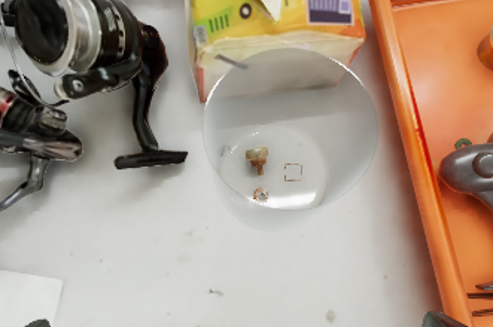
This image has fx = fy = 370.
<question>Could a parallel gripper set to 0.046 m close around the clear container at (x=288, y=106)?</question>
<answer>No</answer>
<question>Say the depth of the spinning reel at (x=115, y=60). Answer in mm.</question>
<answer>About 231 mm from the camera.</answer>
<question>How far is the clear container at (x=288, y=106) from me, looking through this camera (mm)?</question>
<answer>Somewhere near 239 mm.</answer>
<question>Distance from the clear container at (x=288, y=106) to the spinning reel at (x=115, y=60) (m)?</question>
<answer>It's about 0.113 m.</answer>
